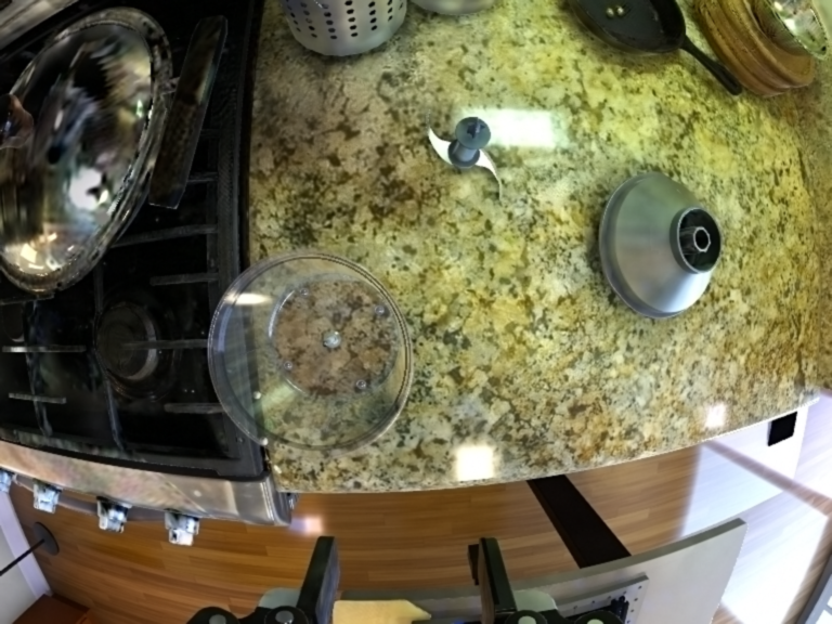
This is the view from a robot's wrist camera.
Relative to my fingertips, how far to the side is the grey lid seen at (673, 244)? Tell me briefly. That's 208 mm right.
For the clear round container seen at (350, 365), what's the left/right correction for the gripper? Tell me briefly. Maybe 54 mm left.
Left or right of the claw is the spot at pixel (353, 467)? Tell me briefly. The spot at pixel (353, 467)? left.
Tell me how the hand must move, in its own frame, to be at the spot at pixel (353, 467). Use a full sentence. The gripper should go 56 mm left, 83 mm down and 211 mm forward.
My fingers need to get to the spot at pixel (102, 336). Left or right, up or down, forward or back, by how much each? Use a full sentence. The move is 334 mm left, 38 mm up and 209 mm forward.
